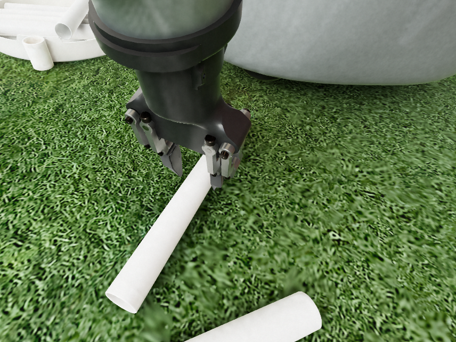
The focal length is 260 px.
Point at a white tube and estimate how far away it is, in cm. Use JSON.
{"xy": [130, 293], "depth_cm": 19.9}
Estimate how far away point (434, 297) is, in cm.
24.2
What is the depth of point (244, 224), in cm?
28.3
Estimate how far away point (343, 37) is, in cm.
33.9
